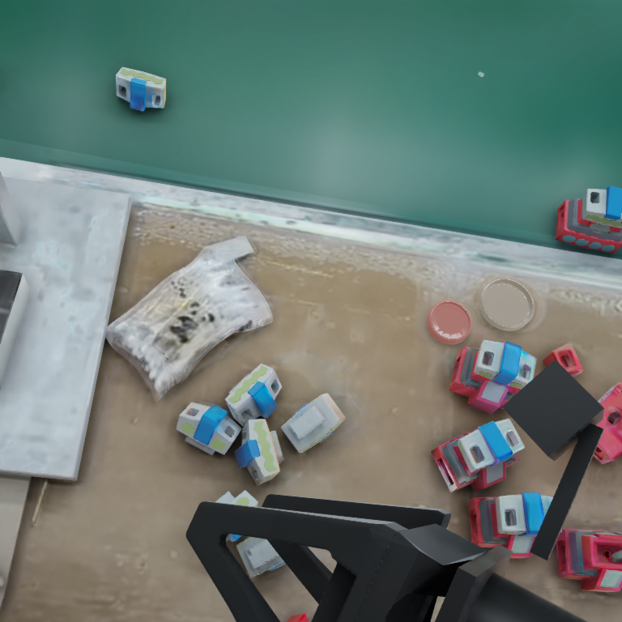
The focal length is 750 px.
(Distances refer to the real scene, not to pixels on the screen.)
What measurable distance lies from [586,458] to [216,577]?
134 mm

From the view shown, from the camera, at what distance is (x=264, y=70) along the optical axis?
2.015ft

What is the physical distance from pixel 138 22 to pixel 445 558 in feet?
1.70

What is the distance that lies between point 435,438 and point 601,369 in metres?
0.14

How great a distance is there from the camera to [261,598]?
0.853 ft

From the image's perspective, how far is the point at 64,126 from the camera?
566 millimetres

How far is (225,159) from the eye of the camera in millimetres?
575

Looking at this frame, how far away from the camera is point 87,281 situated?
0.49 meters

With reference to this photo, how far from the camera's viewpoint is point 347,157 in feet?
1.94

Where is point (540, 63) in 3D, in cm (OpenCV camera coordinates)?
(20.3, -21.8, 66.2)

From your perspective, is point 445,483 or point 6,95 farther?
point 6,95

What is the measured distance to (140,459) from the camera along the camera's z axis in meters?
0.47

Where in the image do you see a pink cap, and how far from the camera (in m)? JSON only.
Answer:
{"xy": [453, 321], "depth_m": 0.536}

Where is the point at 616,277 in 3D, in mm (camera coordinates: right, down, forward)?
(235, -26, 576)

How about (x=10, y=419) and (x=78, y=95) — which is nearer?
(x=10, y=419)

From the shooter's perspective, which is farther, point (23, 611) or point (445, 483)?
point (445, 483)

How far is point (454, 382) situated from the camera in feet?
1.66

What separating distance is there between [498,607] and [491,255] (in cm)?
35.9
